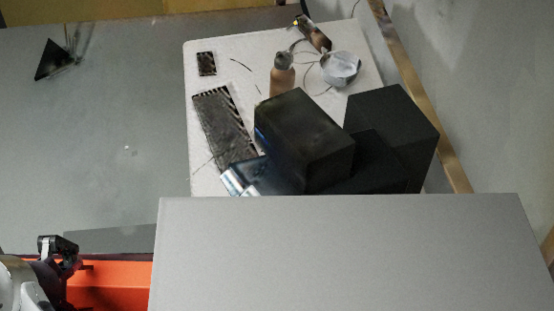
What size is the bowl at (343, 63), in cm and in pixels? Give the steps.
Actual span ≈ 15.4 cm
Edge pixels: (319, 68), (361, 68)
Span in pixels = 361 - 319 = 42 px
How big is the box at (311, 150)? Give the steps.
Actual span ≈ 26.2 cm
Edge pixels: (268, 99), (339, 182)
Span in pixels = √((339 - 268)² + (182 - 99)²) = 109 px
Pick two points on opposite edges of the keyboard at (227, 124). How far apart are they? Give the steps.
Actual span ≈ 15.0 cm
Edge pixels: (205, 135), (241, 118)
Span in pixels = √((241 - 205)² + (135 - 118)²) = 40 px
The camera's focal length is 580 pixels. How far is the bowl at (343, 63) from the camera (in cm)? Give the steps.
Distance from the camera = focal length × actual span / span in pixels = 580 × 15.4 / 42 = 212.7 cm
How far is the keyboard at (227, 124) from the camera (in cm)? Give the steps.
Distance from the camera = focal length × actual span / span in pixels = 580 × 15.0 / 40 = 217.5 cm
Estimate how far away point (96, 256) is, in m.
0.83
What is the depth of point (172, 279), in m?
0.69
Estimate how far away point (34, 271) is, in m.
0.65
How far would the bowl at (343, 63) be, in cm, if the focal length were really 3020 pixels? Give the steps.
Distance from the camera = focal length × actual span / span in pixels = 3020 × 15.4 / 42 = 1107.3 cm
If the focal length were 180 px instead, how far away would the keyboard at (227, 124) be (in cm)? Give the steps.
Distance from the camera = focal length × actual span / span in pixels = 180 × 15.0 / 40 = 67.5 cm
